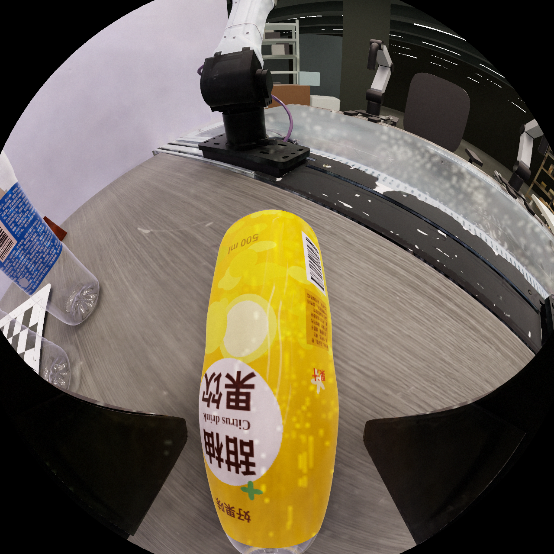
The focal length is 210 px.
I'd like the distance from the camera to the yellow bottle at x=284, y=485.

45 millimeters

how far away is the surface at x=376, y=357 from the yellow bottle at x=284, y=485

105 millimeters

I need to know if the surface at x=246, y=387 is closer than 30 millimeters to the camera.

nope

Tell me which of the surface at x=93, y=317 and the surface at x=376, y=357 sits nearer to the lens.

the surface at x=376, y=357

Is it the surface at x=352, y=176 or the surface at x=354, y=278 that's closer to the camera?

the surface at x=354, y=278

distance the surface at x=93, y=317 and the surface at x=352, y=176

346 millimeters

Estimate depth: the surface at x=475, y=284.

148 millimeters

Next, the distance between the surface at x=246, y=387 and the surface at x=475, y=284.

236 millimeters

